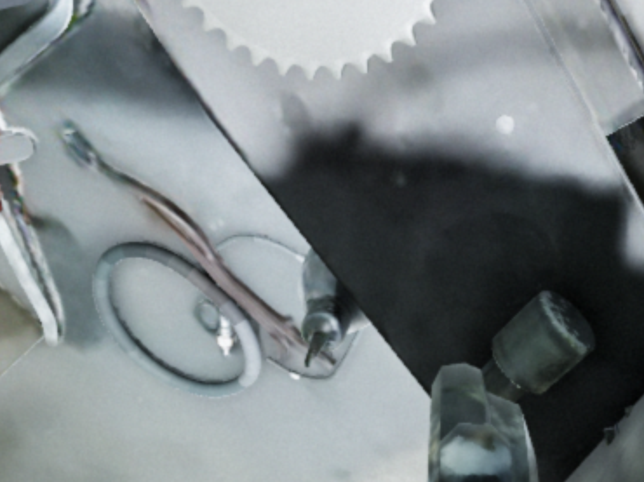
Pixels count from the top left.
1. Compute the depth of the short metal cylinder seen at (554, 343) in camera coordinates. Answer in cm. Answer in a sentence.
The short metal cylinder seen at (554, 343) sits 16.4 cm from the camera.
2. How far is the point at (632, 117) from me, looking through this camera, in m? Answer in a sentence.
The estimated depth of the point at (632, 117) from the camera is 0.173 m.
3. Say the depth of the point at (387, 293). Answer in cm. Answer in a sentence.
The camera sees the point at (387, 293) at a depth of 19.2 cm.
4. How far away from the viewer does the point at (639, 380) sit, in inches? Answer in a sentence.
Along the camera's viewing axis, the point at (639, 380) is 7.2 in out.
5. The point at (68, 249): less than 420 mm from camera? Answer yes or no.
no
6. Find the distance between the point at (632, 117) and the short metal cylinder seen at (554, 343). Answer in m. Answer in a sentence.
The short metal cylinder seen at (554, 343) lies at a distance from the point at (632, 117) of about 0.061 m.
